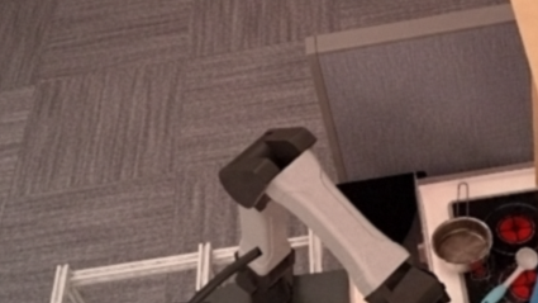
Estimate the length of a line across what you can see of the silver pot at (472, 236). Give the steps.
Real size ≈ 8.3 cm
Edges: (446, 220), (491, 244)
Size in the image = √((491 − 446)² + (244 − 220)²) = 51 px
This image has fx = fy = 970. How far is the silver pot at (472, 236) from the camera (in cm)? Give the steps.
Depth = focal length × real size ÷ size in the image = 970 × 8.3 ÷ 51 = 157.9 cm
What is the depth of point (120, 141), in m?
2.89
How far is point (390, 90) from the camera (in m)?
1.66
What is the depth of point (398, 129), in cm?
172.1
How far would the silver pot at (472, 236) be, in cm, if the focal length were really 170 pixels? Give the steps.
Depth = focal length × real size ÷ size in the image = 170 × 8.3 ÷ 51 = 27.7 cm
